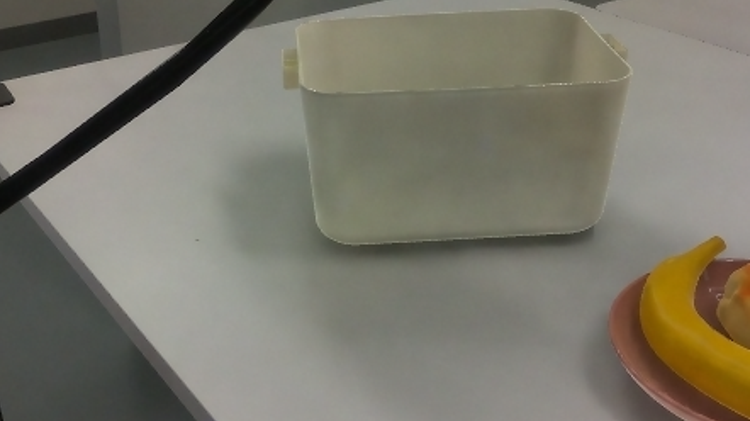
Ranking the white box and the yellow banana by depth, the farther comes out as the white box.
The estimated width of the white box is 23.1 cm.
